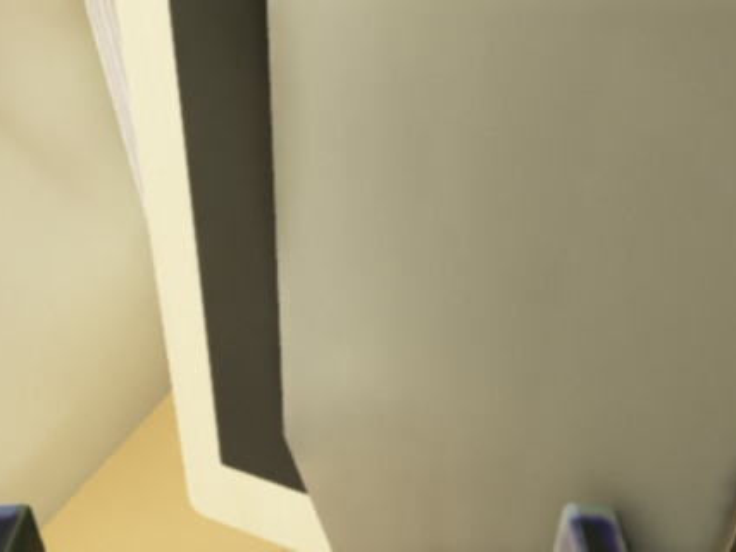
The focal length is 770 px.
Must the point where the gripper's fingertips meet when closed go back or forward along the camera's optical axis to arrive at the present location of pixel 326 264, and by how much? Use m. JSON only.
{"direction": "forward", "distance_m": 0.118}

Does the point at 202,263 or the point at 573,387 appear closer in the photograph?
the point at 573,387

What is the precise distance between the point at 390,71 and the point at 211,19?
0.157 meters

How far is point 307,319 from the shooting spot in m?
0.295

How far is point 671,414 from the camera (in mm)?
108

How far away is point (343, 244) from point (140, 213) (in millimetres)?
1357

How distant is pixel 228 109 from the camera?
1.072ft

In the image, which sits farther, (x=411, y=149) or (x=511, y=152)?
(x=411, y=149)

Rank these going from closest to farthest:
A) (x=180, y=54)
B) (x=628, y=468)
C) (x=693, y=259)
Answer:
1. (x=693, y=259)
2. (x=628, y=468)
3. (x=180, y=54)

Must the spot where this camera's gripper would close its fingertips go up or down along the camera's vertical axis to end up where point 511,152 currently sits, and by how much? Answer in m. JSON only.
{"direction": "up", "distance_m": 0.059}

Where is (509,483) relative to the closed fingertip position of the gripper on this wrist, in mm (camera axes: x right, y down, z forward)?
(41, 5, 19)

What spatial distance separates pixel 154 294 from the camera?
157.6 cm

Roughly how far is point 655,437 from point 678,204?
35 millimetres

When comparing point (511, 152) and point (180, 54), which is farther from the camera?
point (180, 54)

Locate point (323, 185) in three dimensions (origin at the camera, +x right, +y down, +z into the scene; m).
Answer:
(-0.014, -0.029, 0.245)

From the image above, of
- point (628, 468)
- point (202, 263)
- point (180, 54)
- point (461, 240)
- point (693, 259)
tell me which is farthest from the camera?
point (202, 263)

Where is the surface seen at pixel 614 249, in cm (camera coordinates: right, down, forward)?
(3.6, -0.4, 11.3)

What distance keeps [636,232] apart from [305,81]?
15.7 cm

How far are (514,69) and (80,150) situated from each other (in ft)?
4.406

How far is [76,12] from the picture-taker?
131.0 centimetres

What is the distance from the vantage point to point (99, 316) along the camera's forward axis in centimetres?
143.1

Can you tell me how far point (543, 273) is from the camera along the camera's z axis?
0.132 m

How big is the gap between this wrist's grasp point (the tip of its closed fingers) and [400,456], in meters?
0.084

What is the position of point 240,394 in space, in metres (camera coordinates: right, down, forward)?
(-0.069, 0.064, 0.415)

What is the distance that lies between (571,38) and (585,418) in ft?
0.198

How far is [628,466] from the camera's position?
11.9cm

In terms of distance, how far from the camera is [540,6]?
120 mm
